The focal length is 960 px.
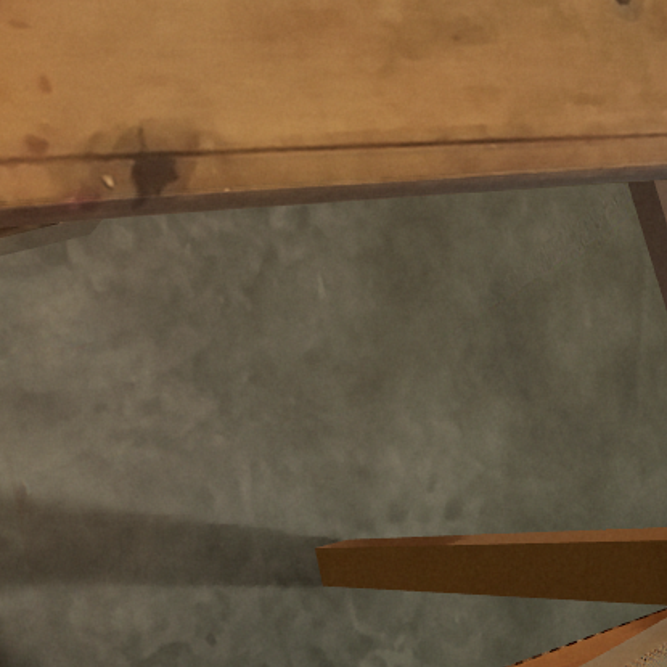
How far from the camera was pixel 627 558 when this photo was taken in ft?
1.816

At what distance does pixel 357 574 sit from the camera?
2.794 ft

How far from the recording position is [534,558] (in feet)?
2.064

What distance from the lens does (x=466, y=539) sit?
0.731 metres

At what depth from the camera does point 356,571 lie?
2.800 feet

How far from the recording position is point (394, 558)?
791 mm

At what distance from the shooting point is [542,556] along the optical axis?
62.2 cm

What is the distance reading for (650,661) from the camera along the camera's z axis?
0.150 metres
